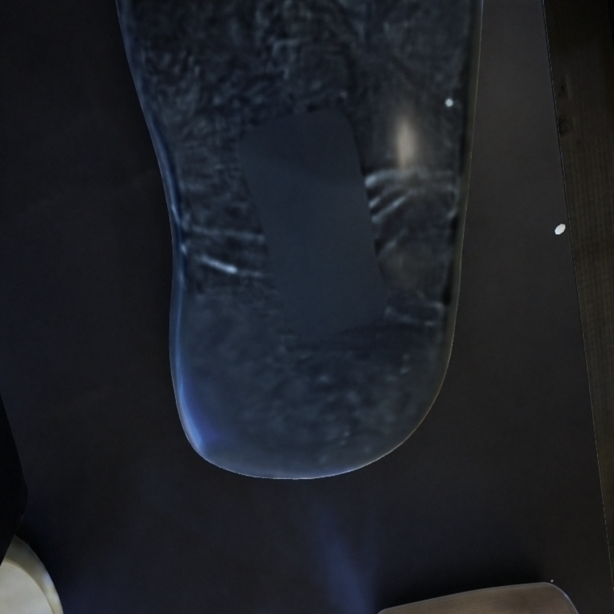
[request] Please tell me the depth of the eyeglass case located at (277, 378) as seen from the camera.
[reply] 16.7 cm or so.
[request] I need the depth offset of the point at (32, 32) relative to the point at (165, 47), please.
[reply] Roughly 3.1 cm farther from the camera.
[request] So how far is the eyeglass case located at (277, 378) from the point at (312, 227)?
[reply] Estimated: 4.1 cm.
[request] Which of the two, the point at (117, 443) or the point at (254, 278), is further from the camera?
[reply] Farther: the point at (117, 443)
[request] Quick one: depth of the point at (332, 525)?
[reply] Around 26.2 cm.
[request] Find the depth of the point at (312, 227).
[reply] About 14.6 cm from the camera.
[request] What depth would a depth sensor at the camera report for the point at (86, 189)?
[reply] Roughly 18.3 cm from the viewpoint.
